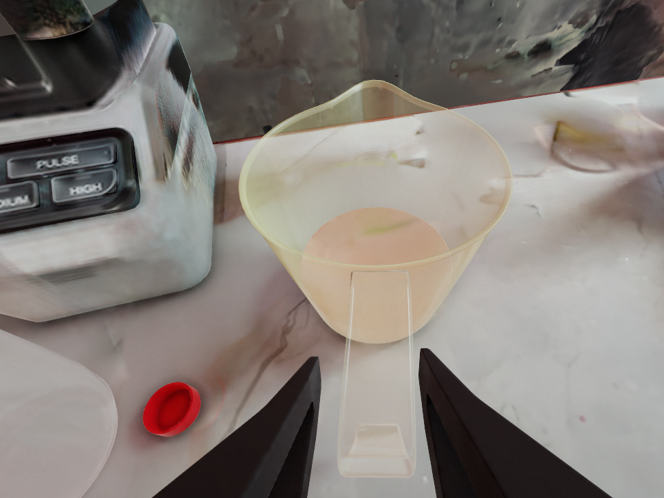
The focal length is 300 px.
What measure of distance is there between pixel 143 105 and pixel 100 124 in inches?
1.11

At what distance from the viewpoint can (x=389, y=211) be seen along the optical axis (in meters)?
0.257

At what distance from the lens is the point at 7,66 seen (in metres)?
0.200

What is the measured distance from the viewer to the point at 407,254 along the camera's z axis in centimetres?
22.6

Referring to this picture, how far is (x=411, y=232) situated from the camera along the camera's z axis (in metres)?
0.239

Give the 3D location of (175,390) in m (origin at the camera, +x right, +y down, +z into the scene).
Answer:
(-0.105, 0.099, 0.225)

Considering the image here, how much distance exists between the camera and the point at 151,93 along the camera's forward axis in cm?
22.8

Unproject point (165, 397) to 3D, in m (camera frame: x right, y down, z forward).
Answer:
(-0.110, 0.102, 0.223)

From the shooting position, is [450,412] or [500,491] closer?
[500,491]

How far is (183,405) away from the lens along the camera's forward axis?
219 millimetres

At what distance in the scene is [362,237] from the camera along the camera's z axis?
0.799ft

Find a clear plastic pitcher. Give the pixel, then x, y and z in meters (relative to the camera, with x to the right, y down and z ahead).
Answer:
[333,198], at (0.005, -0.042, 0.250)

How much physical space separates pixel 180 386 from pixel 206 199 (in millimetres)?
175

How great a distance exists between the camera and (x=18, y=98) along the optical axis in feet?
0.687

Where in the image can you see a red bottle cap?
(169,412)

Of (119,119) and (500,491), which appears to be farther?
(119,119)

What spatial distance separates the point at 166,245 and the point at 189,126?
12.9cm

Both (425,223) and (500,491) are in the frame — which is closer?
(500,491)

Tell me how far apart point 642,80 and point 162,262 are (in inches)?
27.92
